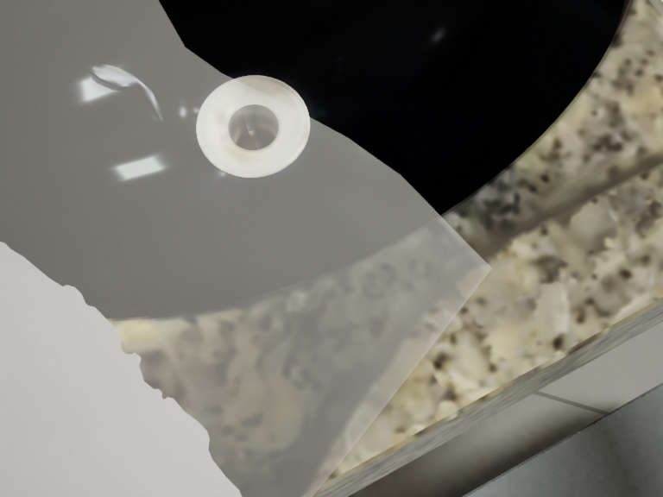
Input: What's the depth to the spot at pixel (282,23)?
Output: 530 mm.
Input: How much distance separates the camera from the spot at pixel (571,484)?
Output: 767 mm.
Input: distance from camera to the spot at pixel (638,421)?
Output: 782 mm.
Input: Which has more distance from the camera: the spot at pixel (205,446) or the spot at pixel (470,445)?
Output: The spot at pixel (470,445).
